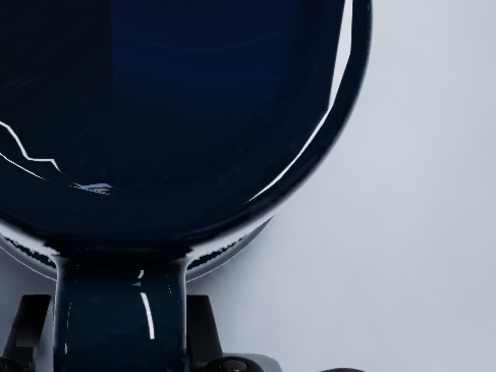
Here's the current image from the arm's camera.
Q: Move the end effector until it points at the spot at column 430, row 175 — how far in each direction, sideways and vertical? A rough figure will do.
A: Go 9 cm to the right and 3 cm up.
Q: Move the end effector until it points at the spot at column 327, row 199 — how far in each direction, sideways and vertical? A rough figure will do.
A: Go 6 cm to the right and 2 cm up.
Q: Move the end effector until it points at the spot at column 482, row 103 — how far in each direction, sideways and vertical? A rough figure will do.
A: Go 11 cm to the right and 5 cm up.
